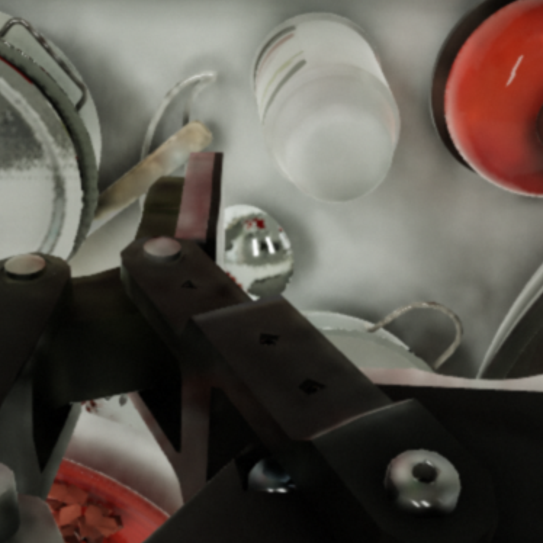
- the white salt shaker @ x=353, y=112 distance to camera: 0.219 metres
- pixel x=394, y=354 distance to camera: 0.327 metres
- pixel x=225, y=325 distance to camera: 0.097 metres
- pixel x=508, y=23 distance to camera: 0.259 metres
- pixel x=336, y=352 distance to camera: 0.093 metres
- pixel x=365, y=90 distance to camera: 0.228 metres
